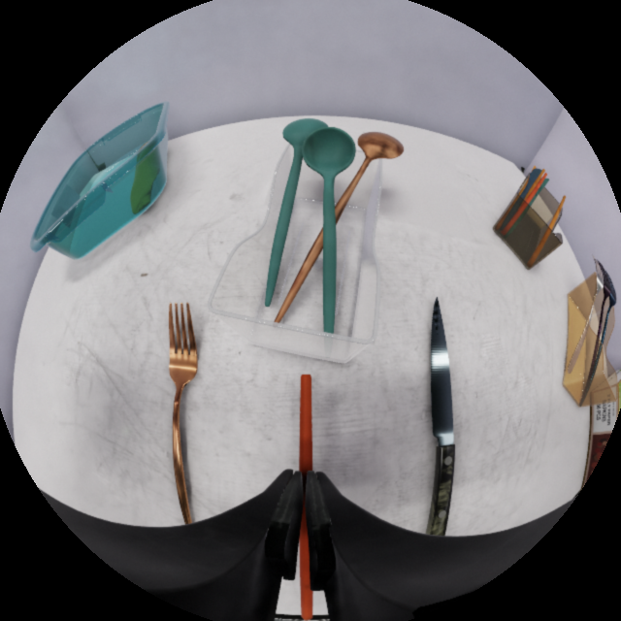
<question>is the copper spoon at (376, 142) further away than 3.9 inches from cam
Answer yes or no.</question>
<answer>yes</answer>
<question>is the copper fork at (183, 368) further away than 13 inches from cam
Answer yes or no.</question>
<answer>no</answer>
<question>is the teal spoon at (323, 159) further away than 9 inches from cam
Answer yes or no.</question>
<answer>no</answer>
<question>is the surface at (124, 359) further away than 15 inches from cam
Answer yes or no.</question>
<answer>no</answer>
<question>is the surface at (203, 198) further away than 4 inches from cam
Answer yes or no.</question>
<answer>yes</answer>
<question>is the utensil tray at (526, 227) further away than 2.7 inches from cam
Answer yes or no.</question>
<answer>yes</answer>
